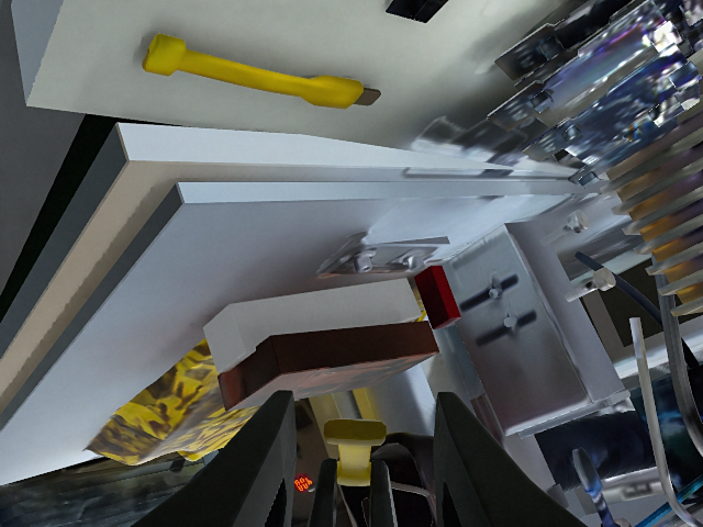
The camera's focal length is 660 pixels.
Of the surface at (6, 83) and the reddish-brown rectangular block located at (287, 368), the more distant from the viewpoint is the reddish-brown rectangular block located at (287, 368).
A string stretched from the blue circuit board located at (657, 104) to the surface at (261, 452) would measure 18.1 centimetres.
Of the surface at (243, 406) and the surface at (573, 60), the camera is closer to the surface at (573, 60).
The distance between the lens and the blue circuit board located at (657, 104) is 21.0 centimetres.
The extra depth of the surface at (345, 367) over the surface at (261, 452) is 18.2 centimetres.
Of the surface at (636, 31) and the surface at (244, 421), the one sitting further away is the surface at (244, 421).
